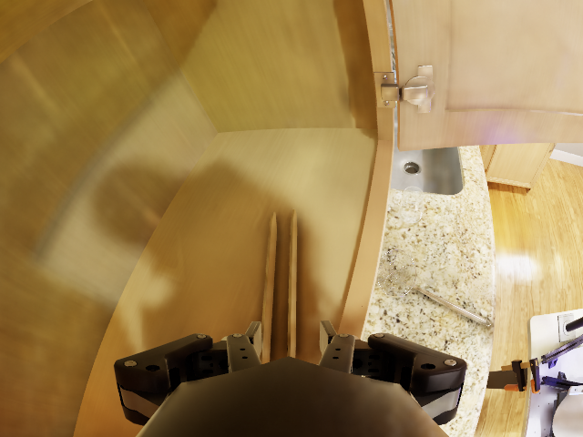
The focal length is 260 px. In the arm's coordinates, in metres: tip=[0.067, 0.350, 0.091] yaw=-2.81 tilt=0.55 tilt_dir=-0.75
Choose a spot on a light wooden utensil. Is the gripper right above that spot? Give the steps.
Light wooden utensil: pixel (268, 326)
Going straight down, the gripper lands at: (302, 340)
Gap right in the picture ≈ -0.027 m
Gap up in the picture ≈ 0.011 m
Picture right, in the arm's axes = (cos(yaw), sin(yaw)) = (cos(-2.81), sin(-2.81)) = (-0.946, -0.326)
Picture up, in the arm's axes = (-sin(yaw), cos(yaw)) = (0.326, -0.946)
Move = gap right × picture right + gap up × picture up = -0.027 × (-0.946, -0.326) + 0.011 × (0.326, -0.946) = (0.029, -0.002) m
Target = tip + move = (0.067, 0.350) + (0.029, -0.002) = (0.096, 0.348) m
Distance to move = √(0.029² + (-0.002)²) = 0.029 m
Lined up (within 0.02 m)? 0.029 ≥ 0.02, so no
